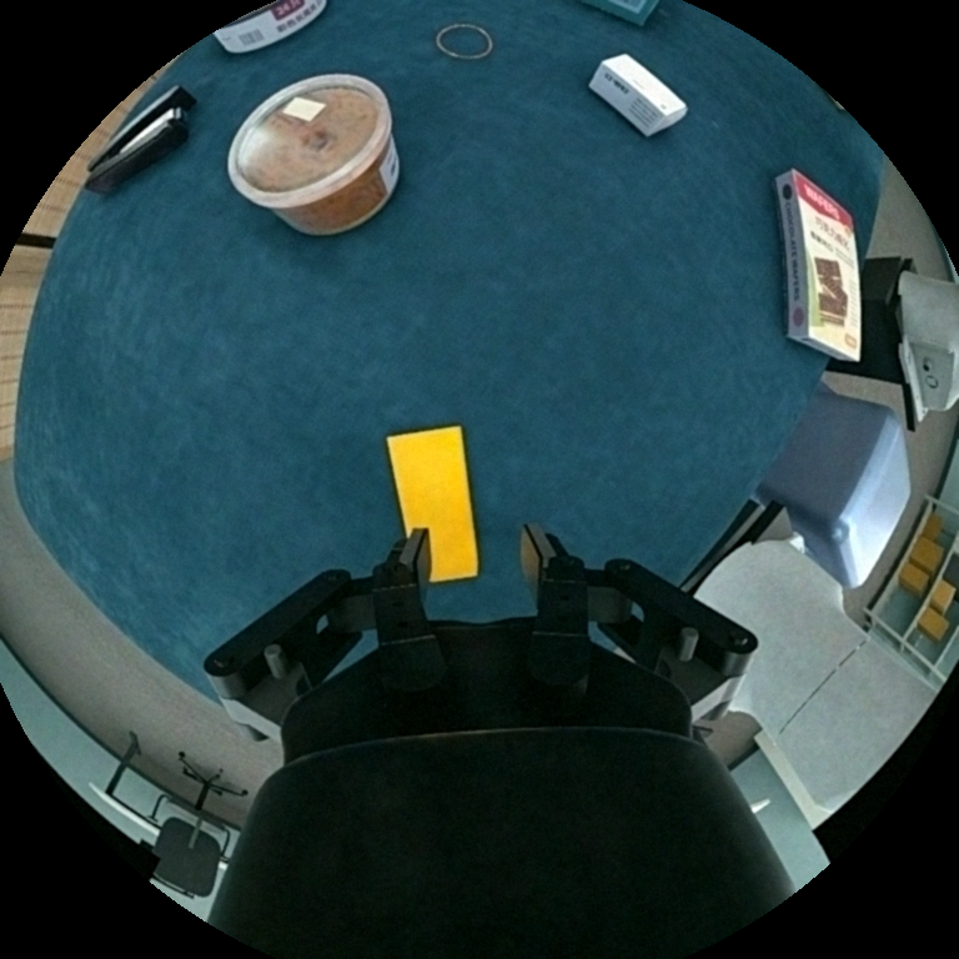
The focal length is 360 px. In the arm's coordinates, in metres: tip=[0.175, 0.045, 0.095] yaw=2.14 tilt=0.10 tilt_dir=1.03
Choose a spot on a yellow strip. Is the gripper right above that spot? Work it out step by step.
Yellow strip: pixel (435, 466)
Going straight down, the gripper lands at: (468, 493)
Offset right in the image: about -0.020 m
Offset up in the image: about 0.019 m
Image right, in the arm's axes = (cos(yaw), sin(yaw)) = (cos(2.14), sin(2.14)) = (-0.539, 0.842)
Image up, in the arm's axes = (-sin(yaw), cos(yaw)) = (-0.842, -0.539)
Move = offset right * image right + offset up * image up = -0.020 * (-0.539, 0.842) + 0.019 * (-0.842, -0.539) = (-0.005, -0.027) m
Target = tip + move = (0.175, 0.045) + (-0.005, -0.027) = (0.170, 0.018) m
Length of the move = sqrt((-0.005)^2 + (-0.027)^2) = 0.027 m
Lined up (within 0.02 m)? 0.027 >= 0.02, so no
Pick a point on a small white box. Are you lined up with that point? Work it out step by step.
Small white box: pixel (644, 116)
Going straight down, the gripper lands at: (468, 493)
Offset right in the image: about 0.125 m
Offset up in the image: about 0.267 m
Image right, in the arm's axes = (cos(yaw), sin(yaw)) = (cos(2.14), sin(2.14)) = (-0.539, 0.842)
Image up, in the arm's axes = (-sin(yaw), cos(yaw)) = (-0.842, -0.539)
Move = offset right * image right + offset up * image up = 0.125 * (-0.539, 0.842) + 0.267 * (-0.842, -0.539) = (-0.292, -0.039) m
Target = tip + move = (0.175, 0.045) + (-0.292, -0.039) = (-0.117, 0.006) m
Length of the move = sqrt((-0.292)^2 + (-0.039)^2) = 0.295 m
Lined up (within 0.02 m)? 0.295 >= 0.02, so no
